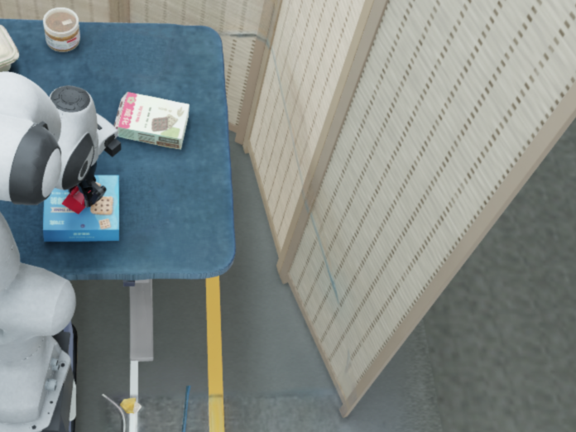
Depth-wise, point (276, 70) exceeds point (46, 168) by 1.33 meters.
Point (295, 160) is at a depth of 2.30 meters.
Compared with point (27, 161), point (40, 10) is farther from the lens by 1.62 meters.
